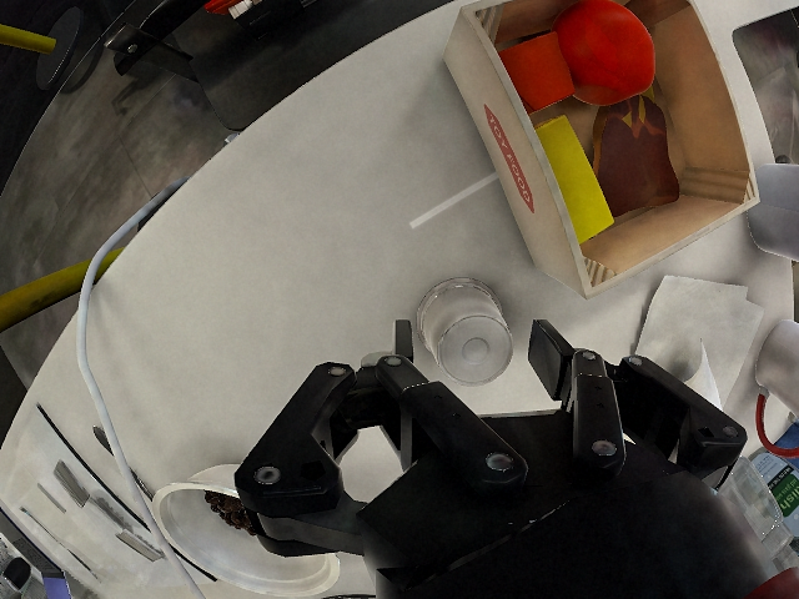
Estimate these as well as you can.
Forward distance along the gripper's axis, fingertips to the spot at <563, 167>, in centimeters? Digits only.
0.9

Say whether the arm needs to shift left or right to align with the red white mug located at <777, 351>.
right

In this wrist-cam shot, is the spot at <563, 167> on the left or the right side of the fingers?
right

